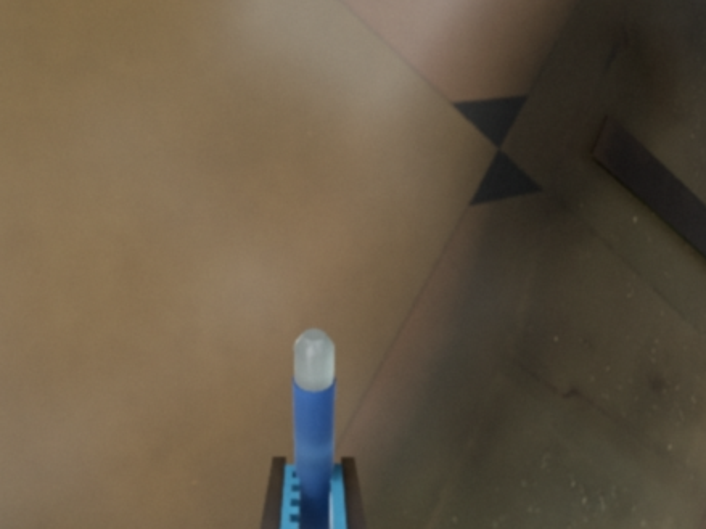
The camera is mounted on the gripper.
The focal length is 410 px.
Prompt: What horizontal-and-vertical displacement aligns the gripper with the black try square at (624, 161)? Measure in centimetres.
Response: 20.2 cm to the right and 5.9 cm up.

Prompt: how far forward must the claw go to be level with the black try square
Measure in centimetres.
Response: 19.5 cm.

